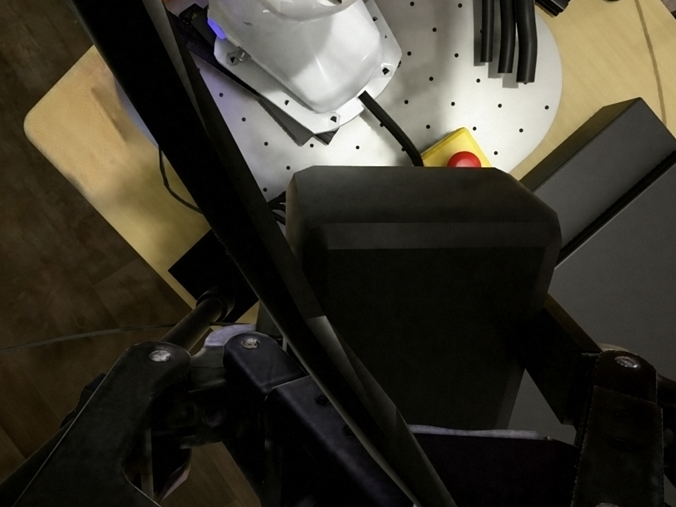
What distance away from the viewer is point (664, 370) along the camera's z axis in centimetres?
58.2

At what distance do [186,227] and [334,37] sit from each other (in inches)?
12.23

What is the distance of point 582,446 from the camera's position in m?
0.09

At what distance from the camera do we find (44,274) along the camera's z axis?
1.43 metres

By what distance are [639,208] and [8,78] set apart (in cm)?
147.1

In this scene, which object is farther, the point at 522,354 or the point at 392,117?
the point at 392,117

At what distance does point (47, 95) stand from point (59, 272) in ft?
2.96

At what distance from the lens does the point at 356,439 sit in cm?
8.3

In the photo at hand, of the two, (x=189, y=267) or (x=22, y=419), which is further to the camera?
(x=22, y=419)

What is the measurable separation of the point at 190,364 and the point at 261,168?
1.856 ft

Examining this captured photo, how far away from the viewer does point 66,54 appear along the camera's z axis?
1337 mm

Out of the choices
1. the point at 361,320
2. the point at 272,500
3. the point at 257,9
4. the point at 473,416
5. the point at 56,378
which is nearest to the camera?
the point at 272,500

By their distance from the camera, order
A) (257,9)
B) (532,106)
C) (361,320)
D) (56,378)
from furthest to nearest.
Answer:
(56,378) → (532,106) → (257,9) → (361,320)

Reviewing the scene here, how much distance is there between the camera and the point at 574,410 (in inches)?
5.30

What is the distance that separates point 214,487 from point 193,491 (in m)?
0.06

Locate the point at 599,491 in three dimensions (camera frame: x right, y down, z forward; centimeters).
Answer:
(3.8, 3.5, 7.8)

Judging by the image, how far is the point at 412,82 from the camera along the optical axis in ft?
2.10

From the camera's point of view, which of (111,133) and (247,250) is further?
(111,133)

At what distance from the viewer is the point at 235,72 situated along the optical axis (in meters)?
0.59

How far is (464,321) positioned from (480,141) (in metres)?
0.55

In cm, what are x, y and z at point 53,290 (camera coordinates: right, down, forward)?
(-78.4, 10.1, 143.2)

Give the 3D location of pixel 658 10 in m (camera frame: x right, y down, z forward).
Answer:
(0.384, -0.291, 0.631)

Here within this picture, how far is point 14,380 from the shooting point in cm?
147.1
